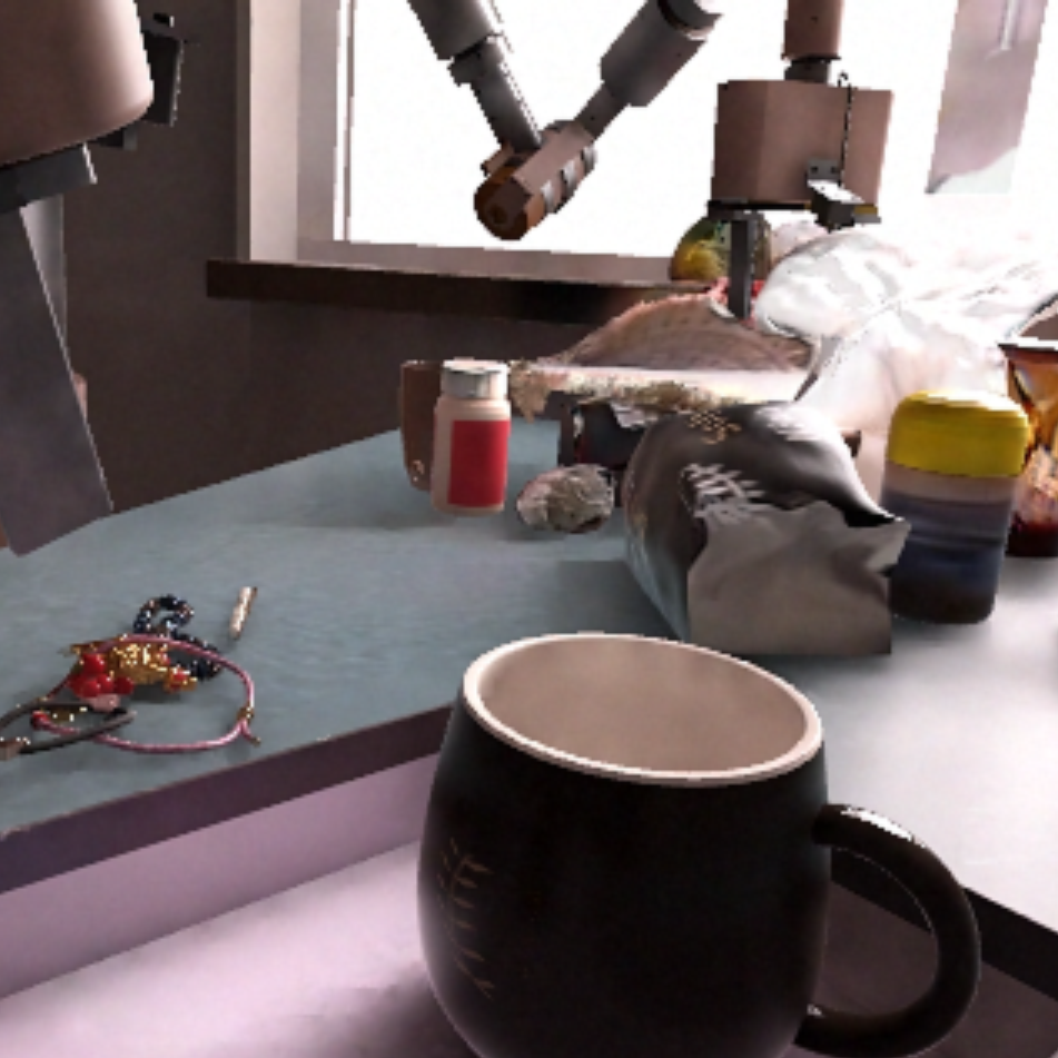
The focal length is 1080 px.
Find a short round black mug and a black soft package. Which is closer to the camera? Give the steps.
Short round black mug: pixel (602, 892), depth ≈ 18.7 cm
Black soft package: pixel (762, 575), depth ≈ 46.6 cm
Compare the depths: 18.7 < 46.6
Answer: short round black mug
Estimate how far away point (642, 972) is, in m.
0.188
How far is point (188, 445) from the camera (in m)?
1.389
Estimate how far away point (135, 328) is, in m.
1.386
